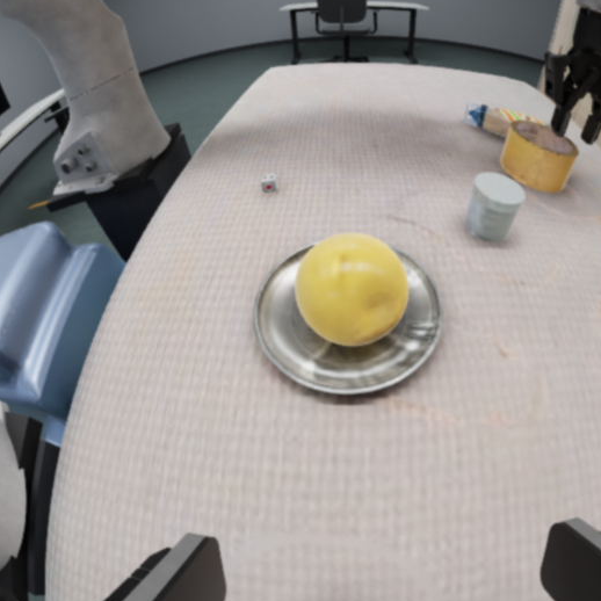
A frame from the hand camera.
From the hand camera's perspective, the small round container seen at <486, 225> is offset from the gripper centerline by 6.6in up.
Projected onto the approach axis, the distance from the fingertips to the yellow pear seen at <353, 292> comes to 4.1in.
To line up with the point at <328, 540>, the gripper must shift left.
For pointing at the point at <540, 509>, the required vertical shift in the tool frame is down.
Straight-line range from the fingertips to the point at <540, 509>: 6.3in.
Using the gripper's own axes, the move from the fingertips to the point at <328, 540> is 0.9in to the left, 2.2in down and 4.0in forward.
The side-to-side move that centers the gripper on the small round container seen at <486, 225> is 4.4in to the right.
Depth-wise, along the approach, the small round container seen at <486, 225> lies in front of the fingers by 7.7in.
